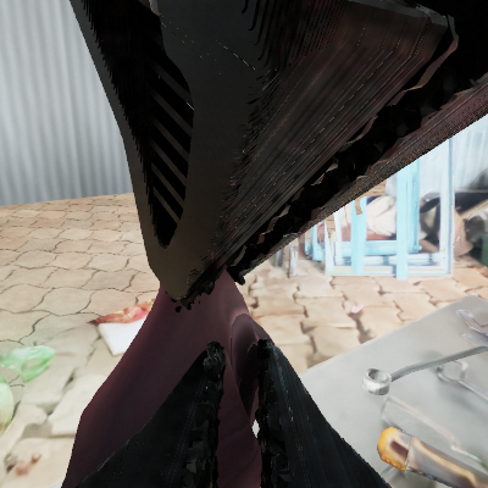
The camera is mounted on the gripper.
In image space, the end effector points at the orange tipped screwdriver at <447, 467> after moving down.
You point straight at the small silver spanner at <382, 380> after moving 143 mm right and 271 mm down.
Relative to the jaws, the side-to-side position of the orange tipped screwdriver at <447, 467> is 153 mm right.
For the fingertips to be even with the orange tipped screwdriver at <447, 467>, the arm must advance 130 mm.
